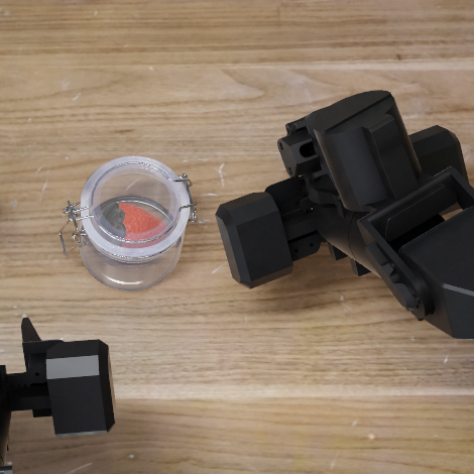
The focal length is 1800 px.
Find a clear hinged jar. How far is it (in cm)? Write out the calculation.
Pixel: (128, 211)
Endpoints: (80, 198), (182, 247)
Size in the image = sqrt((182 - 80)**2 + (247 - 198)**2) = 113 px
Real size ~ 8.7 cm
Depth = focal length * real size / size in the image = 1800 * 8.7 / 113 = 138.6 cm
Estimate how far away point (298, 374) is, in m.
1.379
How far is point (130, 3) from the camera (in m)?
1.505
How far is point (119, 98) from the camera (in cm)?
146.7
